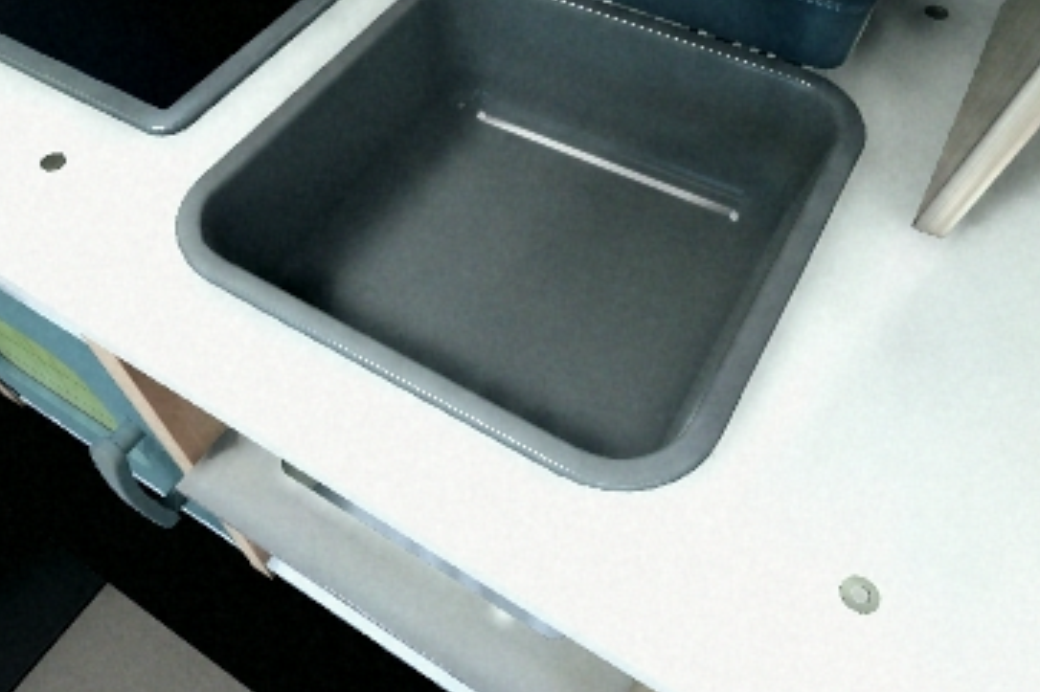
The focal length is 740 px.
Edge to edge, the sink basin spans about 16 centimetres.
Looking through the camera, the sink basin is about 29 centimetres away.
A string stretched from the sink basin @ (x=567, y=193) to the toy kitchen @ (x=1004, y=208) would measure 14 centimetres.
